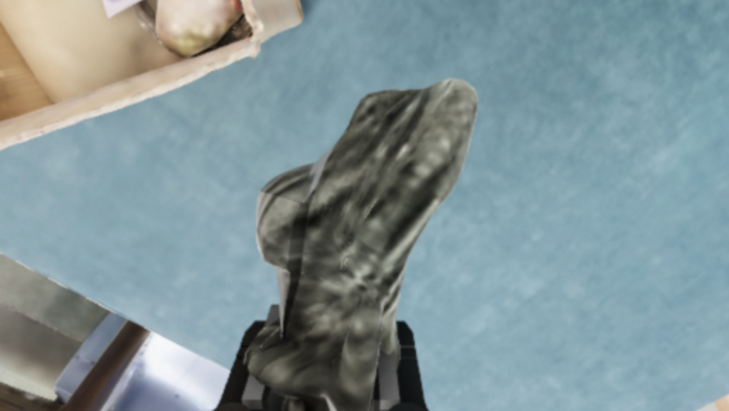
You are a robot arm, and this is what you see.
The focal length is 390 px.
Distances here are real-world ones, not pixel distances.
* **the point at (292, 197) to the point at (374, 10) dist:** 0.233 m
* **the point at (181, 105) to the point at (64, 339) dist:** 1.655 m
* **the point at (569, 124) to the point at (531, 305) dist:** 0.206 m
